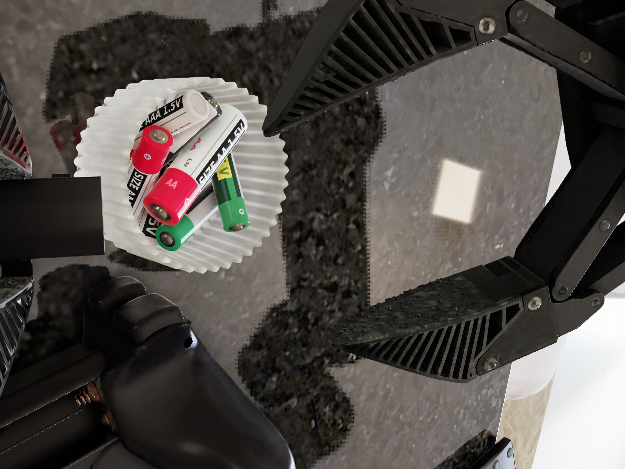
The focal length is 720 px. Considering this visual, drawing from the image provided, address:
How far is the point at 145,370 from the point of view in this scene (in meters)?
0.25

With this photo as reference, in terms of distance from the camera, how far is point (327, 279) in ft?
1.14

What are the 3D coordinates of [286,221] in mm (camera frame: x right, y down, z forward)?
(-12, -6, 325)

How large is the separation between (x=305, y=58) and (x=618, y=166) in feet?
0.37

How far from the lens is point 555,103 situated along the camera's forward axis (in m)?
0.45

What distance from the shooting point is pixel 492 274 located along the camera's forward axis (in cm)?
25.8

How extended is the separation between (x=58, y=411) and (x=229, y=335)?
87 mm

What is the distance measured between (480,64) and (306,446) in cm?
22.5

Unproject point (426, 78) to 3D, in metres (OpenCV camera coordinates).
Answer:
(0.059, -0.080, 0.372)

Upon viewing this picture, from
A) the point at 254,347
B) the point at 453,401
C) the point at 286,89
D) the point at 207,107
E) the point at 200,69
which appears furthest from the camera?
the point at 453,401

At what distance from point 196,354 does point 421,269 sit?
16.6 cm

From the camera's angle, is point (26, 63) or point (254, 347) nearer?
point (26, 63)

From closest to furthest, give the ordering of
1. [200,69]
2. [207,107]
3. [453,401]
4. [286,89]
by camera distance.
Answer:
[286,89]
[207,107]
[200,69]
[453,401]

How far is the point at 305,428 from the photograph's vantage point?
1.151 feet

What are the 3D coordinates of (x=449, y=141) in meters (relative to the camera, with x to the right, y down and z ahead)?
(0.074, -0.050, 0.391)

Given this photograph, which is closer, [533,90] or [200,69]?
[200,69]

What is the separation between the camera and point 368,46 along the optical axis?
0.20 meters

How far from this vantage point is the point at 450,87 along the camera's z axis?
1.265 ft

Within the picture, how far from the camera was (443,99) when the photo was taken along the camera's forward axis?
38.3cm

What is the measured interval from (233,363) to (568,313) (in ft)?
0.47

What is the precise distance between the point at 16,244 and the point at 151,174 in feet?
0.19

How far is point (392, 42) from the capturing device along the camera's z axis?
20.7 centimetres

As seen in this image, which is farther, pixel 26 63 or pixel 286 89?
pixel 26 63
